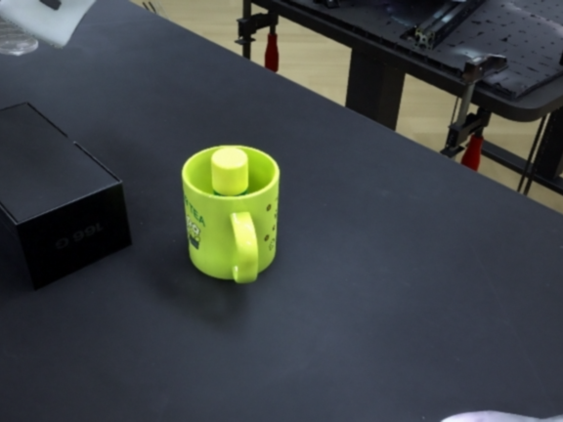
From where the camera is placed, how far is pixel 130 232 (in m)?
0.59

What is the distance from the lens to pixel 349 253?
0.60 metres

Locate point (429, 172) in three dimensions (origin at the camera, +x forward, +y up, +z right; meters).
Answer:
(0.726, 0.046, 0.176)

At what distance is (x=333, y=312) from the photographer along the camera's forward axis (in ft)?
1.78

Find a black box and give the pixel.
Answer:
(81,233)

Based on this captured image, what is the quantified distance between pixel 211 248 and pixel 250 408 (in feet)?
0.49

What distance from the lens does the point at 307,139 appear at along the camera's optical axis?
77.7 centimetres

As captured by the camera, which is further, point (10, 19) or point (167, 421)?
point (10, 19)

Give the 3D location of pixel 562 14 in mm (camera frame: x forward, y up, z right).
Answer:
(1095, 353, 504)

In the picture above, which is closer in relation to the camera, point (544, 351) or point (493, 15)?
point (544, 351)

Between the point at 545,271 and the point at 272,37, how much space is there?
0.82 meters

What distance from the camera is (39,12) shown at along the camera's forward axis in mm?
546

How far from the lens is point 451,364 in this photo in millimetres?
499

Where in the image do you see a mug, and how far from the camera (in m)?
[250, 225], 0.509 m

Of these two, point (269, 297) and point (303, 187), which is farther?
point (303, 187)

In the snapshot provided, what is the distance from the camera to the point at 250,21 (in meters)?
1.18

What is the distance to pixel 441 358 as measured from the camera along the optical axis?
1.656 feet

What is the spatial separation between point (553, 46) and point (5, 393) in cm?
91.2

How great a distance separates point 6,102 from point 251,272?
0.51 meters
